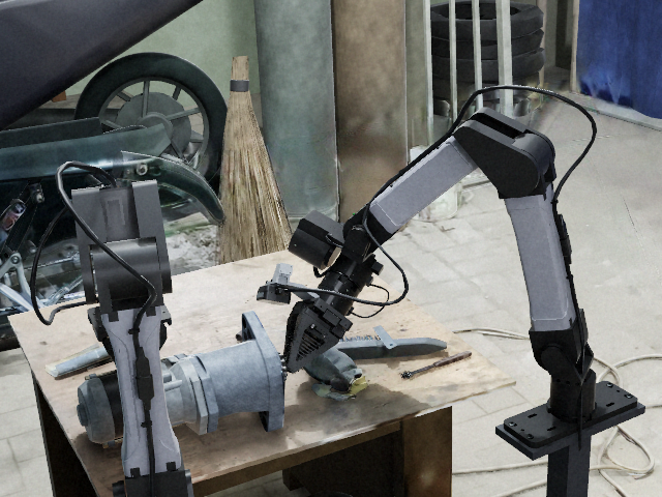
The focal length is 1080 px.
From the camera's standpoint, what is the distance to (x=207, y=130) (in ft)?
10.694

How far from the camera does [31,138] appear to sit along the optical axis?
9.160 feet

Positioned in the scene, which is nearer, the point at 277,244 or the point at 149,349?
the point at 149,349

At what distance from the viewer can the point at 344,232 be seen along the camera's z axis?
153.5 centimetres

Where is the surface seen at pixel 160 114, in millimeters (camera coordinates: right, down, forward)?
(-506, -398, 3201)

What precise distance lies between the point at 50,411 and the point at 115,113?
1542 millimetres

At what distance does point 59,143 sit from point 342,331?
1.338m

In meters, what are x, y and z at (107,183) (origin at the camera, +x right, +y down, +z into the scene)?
(-0.613, -0.177, 2.943)

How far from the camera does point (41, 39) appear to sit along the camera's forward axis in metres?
2.935

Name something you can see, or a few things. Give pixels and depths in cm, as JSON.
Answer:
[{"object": "large grey wire brush", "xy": [373, 349], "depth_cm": 169.4}, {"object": "off-white cord", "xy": [618, 427], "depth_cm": 232.3}, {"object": "grey metal starter motor", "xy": [244, 387], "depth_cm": 146.6}]

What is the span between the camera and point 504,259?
319.1cm

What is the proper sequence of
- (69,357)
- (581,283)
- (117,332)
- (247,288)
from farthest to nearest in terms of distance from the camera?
(581,283) → (247,288) → (69,357) → (117,332)

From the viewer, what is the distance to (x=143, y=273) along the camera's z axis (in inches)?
43.98

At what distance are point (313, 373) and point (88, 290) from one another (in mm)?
606

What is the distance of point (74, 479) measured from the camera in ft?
6.365

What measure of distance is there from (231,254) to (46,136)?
58.9cm

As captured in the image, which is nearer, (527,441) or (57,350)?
(527,441)

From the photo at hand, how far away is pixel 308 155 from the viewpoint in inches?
122.86
